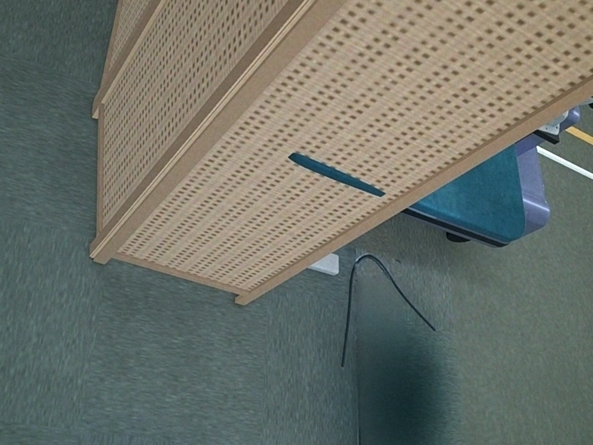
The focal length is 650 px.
how far is the point at (476,130) from the point at (196,190) in real life
A) 1 foot
B) 3 feet
C) 2 feet
C)
Is the point at (328,130) more distant from the camera than 3 feet?
A) No
B) Yes
B)
Report the depth value at the point at (373,74).
A) 4 feet
B) 2 feet
A)
which one closer to camera, the point at (196,190) or the point at (370,134)?
A) the point at (196,190)
B) the point at (370,134)
B)
